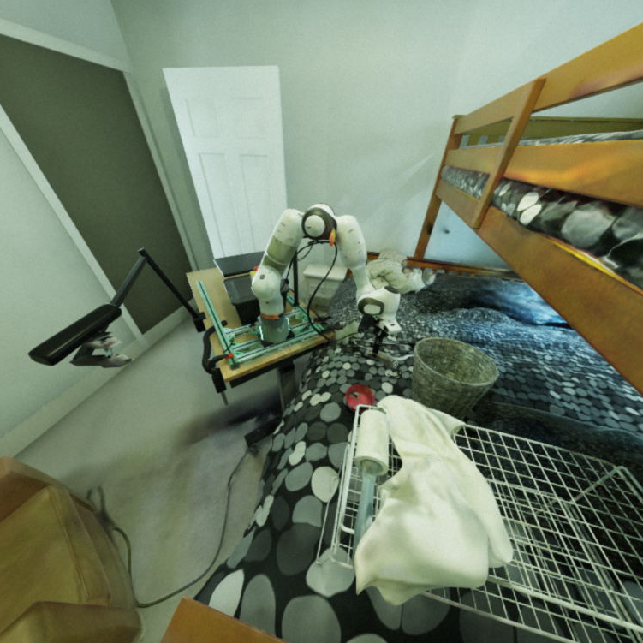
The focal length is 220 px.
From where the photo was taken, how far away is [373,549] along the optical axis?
294mm

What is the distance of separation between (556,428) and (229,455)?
1670 millimetres

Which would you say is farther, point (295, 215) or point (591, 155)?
point (295, 215)

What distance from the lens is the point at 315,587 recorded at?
0.543 m

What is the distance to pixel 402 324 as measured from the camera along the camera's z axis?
4.495 feet

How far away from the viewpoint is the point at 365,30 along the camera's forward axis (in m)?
1.305

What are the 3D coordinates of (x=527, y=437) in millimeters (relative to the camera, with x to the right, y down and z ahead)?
(692, 386, 742)

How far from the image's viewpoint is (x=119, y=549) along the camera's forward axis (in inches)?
45.14

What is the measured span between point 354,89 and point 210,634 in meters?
2.410

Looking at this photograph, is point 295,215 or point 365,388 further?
point 365,388

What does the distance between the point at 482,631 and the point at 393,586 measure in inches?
18.89

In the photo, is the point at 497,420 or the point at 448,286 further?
the point at 448,286

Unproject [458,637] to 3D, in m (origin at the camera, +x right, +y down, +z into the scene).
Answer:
(0.307, 0.703, 0.504)

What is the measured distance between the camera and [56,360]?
45.2 centimetres

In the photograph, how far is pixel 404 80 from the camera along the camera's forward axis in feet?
4.537

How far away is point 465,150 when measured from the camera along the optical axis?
1084mm

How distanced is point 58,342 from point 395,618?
3.088 feet
